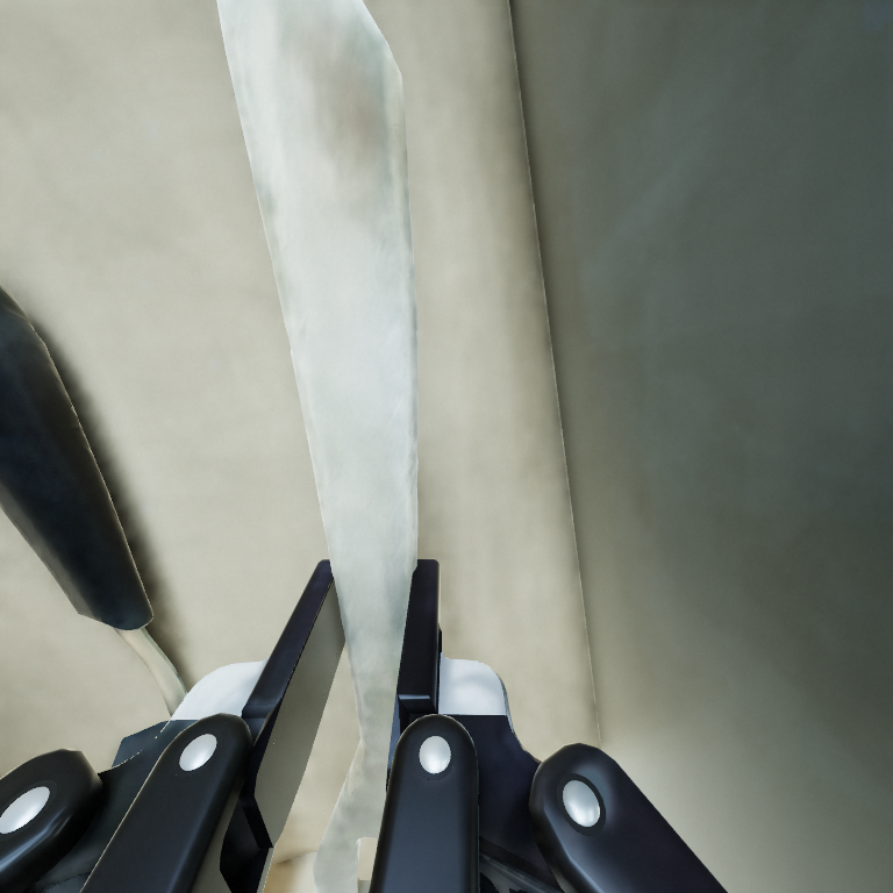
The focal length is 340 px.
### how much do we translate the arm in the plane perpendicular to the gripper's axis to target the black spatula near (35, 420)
Move 3.8 inches left and 1.7 inches up to align with the black spatula near (35, 420).

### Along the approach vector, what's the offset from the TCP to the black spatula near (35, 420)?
Approx. 0.7 inches.

